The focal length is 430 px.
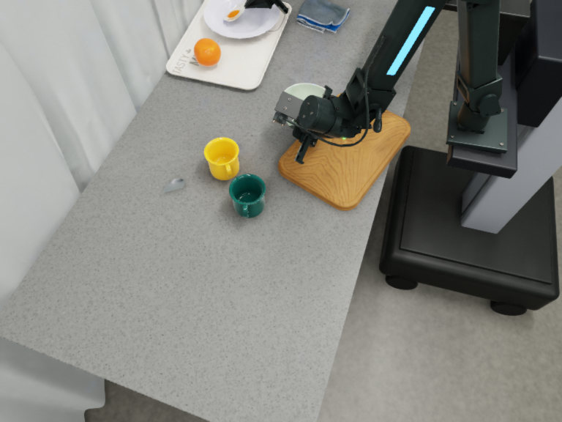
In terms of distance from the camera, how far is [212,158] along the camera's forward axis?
103.2cm

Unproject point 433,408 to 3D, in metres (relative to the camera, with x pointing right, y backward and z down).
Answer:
(0.532, -1.508, 0.688)

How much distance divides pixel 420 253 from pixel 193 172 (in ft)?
2.907

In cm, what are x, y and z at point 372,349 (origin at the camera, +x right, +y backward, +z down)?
(33.9, -160.8, 51.6)

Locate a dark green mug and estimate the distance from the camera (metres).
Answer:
(240,190), 0.983 metres

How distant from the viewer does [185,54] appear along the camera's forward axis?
1.239 m

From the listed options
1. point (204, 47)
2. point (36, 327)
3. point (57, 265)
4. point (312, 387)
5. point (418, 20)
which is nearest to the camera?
point (418, 20)

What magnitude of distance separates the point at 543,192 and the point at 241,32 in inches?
49.44

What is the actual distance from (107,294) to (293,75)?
74.1cm

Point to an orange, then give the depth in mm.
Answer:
(202,51), 1153 mm

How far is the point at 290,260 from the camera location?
3.028 ft

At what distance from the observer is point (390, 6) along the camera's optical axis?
1.346m

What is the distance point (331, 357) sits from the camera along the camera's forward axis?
82.3 centimetres

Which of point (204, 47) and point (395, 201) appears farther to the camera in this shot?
point (395, 201)

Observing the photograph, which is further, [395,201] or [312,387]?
[395,201]

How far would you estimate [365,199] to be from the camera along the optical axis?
99.8 centimetres

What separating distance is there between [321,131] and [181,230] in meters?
0.389

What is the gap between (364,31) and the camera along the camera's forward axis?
4.233ft

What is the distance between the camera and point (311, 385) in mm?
799

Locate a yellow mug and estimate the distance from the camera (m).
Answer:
(223, 169), 0.985 m
